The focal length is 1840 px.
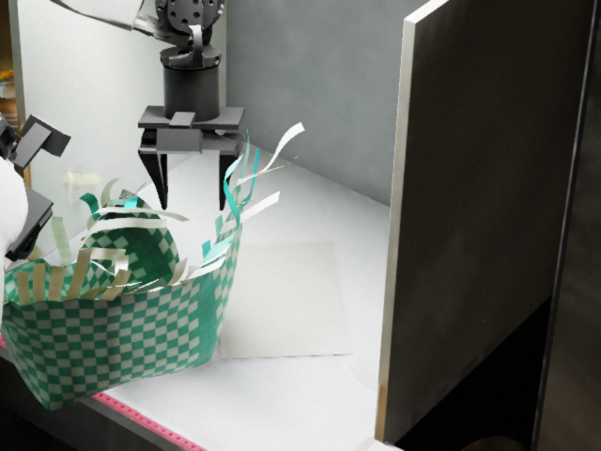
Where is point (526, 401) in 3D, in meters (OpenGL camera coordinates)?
(0.281, -0.219, -2.289)

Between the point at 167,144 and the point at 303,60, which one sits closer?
the point at 167,144

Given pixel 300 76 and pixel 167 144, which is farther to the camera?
pixel 300 76

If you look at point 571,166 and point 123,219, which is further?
point 571,166

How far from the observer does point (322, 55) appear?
89.22 inches

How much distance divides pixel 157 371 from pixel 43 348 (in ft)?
0.459

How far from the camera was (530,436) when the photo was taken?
2351mm

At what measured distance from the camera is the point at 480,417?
2180 mm

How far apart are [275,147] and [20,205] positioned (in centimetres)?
80.0

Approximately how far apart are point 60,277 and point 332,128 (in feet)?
1.895

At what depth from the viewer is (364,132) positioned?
2.284m

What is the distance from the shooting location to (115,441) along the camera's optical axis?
9.722 feet

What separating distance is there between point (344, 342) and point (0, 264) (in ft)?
2.120

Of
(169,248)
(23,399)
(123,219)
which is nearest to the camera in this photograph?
(123,219)

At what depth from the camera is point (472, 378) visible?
2.112 m

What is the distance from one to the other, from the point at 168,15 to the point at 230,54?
0.549 m

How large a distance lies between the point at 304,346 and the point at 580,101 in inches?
16.34

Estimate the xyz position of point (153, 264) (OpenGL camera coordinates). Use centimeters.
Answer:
(-16.7, -4.4, -208.7)

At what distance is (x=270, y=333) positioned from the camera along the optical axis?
2.112m

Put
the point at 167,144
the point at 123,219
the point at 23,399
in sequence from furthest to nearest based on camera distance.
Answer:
1. the point at 23,399
2. the point at 123,219
3. the point at 167,144

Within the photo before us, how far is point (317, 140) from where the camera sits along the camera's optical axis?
7.685ft

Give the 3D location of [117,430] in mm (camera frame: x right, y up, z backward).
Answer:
(-292, -328, -2944)

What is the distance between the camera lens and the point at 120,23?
1.822m
